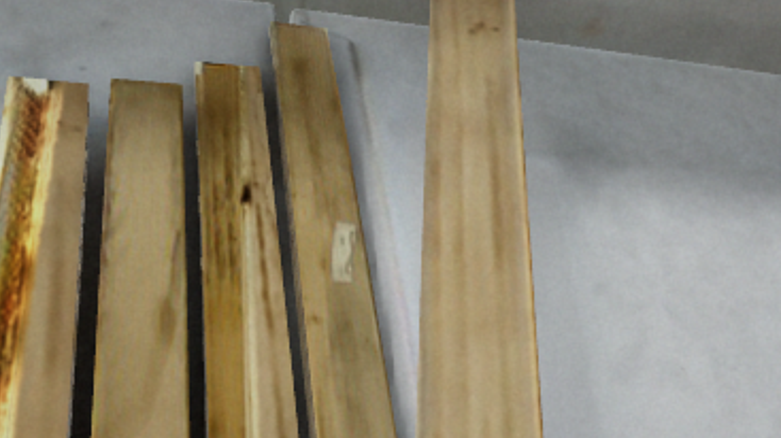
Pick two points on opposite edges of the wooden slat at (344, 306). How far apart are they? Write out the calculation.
Actual size ≈ 3.1 cm
Endpoints: (300, 311), (374, 303)
Apparent size = √((374 - 300)² + (311 - 303)²) = 74 px
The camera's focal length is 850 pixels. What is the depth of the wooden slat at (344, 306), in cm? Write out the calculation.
Distance = focal length · actual size / apparent size = 850 · 3.1 / 74 = 35.6 cm
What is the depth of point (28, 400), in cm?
26.9
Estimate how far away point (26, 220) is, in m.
0.31
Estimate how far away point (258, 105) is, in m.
0.41
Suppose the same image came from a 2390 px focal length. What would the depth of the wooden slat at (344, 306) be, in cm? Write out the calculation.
Distance = focal length · actual size / apparent size = 2390 · 3.1 / 74 = 100.1 cm
